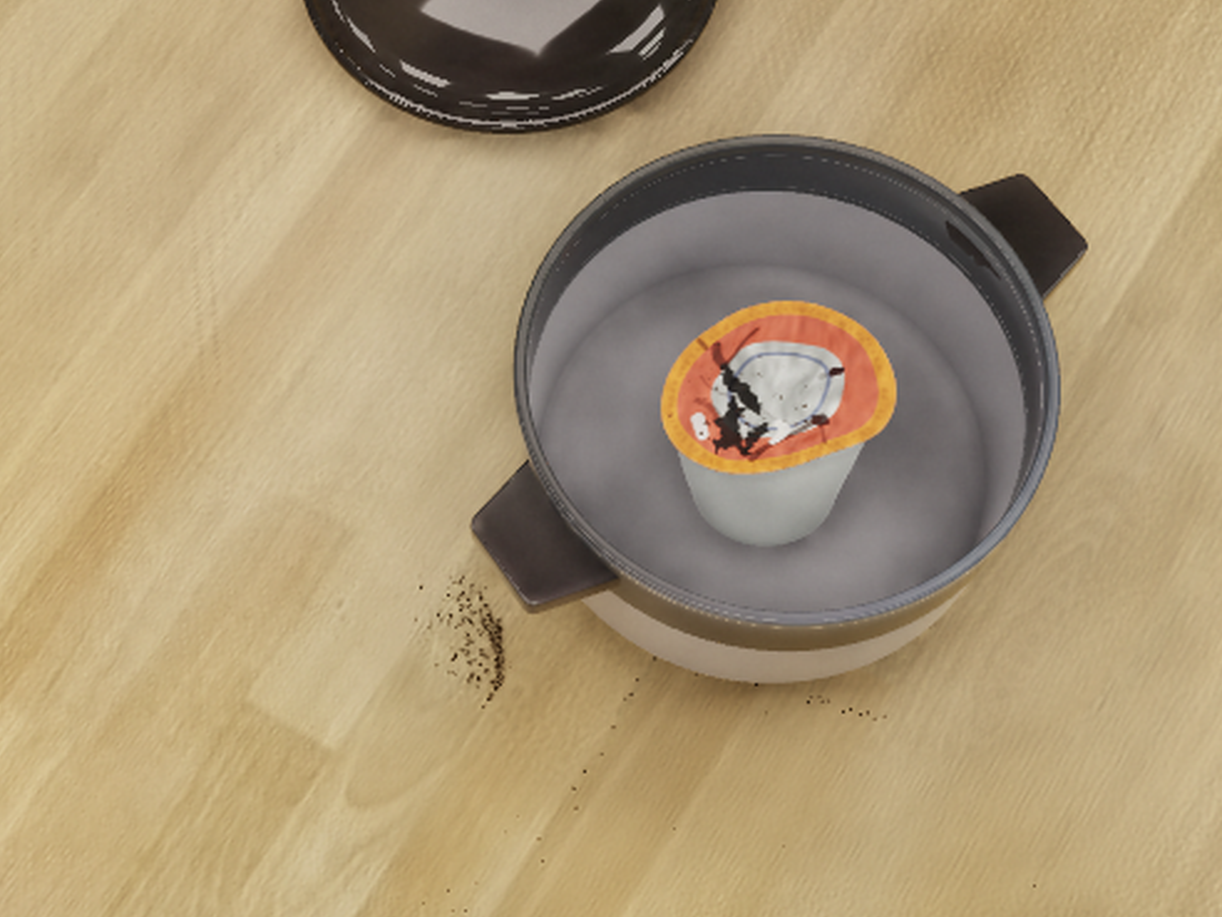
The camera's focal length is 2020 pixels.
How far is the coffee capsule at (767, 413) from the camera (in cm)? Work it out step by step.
Real size ≈ 5.9 cm
Edge pixels: (702, 514), (834, 310)
Size in the image = √((834 - 702)² + (514 - 310)²) = 243 px
Depth = focal length × real size / size in the image = 2020 × 5.9 / 243 = 49.0 cm
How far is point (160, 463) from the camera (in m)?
0.522
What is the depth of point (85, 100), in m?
0.562
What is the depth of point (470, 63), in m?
0.546
